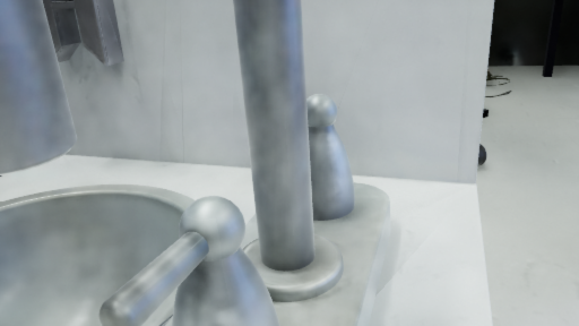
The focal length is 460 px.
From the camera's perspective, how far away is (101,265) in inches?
10.73

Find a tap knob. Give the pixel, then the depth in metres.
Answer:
(209, 268), 0.103 metres

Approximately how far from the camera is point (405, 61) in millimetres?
247

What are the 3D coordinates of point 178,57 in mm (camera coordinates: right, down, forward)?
(-69, -66, 288)

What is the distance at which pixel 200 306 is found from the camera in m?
0.103

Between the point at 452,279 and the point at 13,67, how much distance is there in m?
0.167

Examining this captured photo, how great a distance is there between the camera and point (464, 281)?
179mm

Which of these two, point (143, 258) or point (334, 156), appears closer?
point (334, 156)

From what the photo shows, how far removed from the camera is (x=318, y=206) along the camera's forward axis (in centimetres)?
19.4

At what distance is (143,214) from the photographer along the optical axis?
0.879 ft

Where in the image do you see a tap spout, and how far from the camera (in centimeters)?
(275, 169), 14.1 centimeters

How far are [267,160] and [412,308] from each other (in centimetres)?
7.8

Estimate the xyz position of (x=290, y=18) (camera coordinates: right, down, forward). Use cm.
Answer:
(0.0, -4.0, 12.7)

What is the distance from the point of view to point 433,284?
17.8 centimetres

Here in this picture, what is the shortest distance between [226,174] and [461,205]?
0.461 ft

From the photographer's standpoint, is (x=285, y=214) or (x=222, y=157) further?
(x=222, y=157)

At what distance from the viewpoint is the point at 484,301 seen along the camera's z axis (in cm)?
16.8

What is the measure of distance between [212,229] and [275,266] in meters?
0.061

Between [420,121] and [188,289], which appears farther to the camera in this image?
[420,121]
